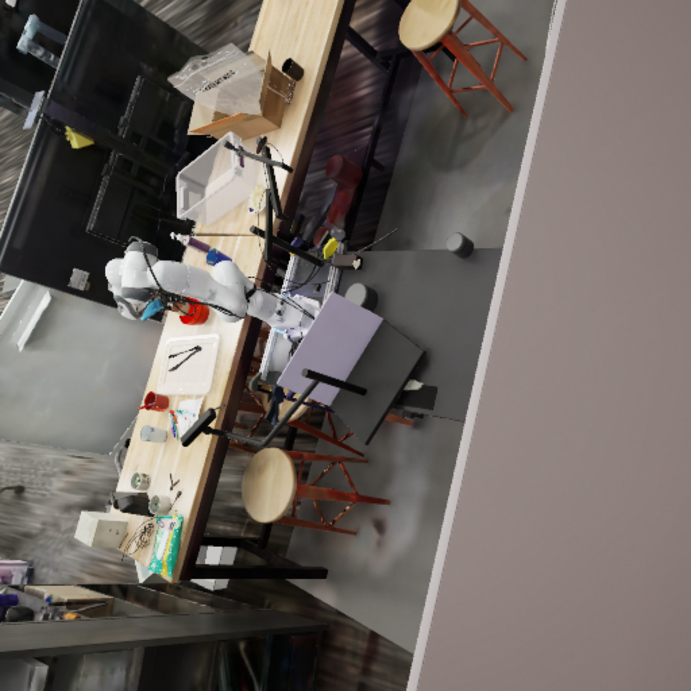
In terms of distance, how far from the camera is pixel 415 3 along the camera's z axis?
314.8cm

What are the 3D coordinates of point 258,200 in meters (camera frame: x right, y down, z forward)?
(-0.390, -0.649, 2.989)

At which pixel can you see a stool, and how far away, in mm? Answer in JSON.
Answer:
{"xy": [298, 410], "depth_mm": 2947}

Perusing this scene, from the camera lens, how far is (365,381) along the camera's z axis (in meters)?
2.368

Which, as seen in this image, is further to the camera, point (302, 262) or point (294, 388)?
point (302, 262)

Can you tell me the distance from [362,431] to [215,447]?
827 mm

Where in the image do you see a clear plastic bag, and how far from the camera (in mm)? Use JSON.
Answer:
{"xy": [234, 91], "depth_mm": 3004}

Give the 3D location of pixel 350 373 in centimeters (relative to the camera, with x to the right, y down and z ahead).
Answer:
(1.7, 10.1, 243.7)

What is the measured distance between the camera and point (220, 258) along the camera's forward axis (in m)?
2.980

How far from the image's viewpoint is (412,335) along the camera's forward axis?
2.317 m

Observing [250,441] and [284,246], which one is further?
[284,246]

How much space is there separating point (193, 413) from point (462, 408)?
1318mm

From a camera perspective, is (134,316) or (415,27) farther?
(415,27)

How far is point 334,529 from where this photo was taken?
3.278 m

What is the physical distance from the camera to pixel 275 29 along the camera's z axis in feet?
10.797

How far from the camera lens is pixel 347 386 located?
2269mm

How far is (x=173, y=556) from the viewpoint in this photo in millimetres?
2738

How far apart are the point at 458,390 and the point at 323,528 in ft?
4.563

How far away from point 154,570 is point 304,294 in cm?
130.7
